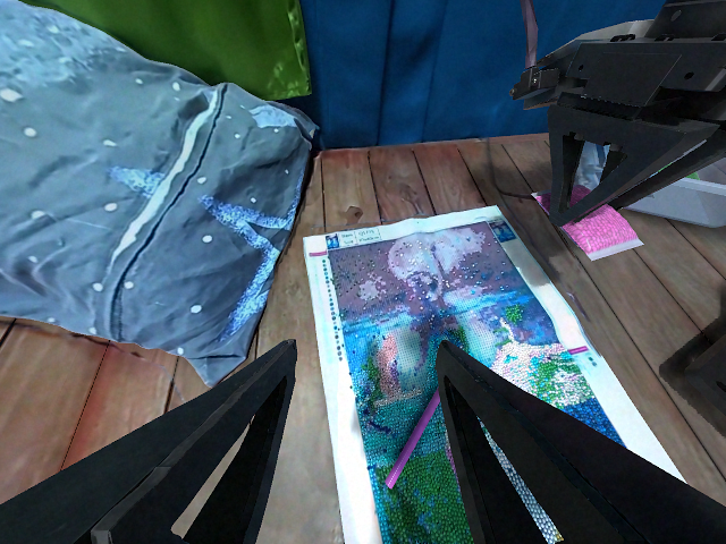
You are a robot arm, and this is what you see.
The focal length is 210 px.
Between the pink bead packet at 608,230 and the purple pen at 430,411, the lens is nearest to the pink bead packet.
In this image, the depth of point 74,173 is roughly 19.6 cm.
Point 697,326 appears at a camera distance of 24.4 cm.
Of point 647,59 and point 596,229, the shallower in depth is point 647,59.
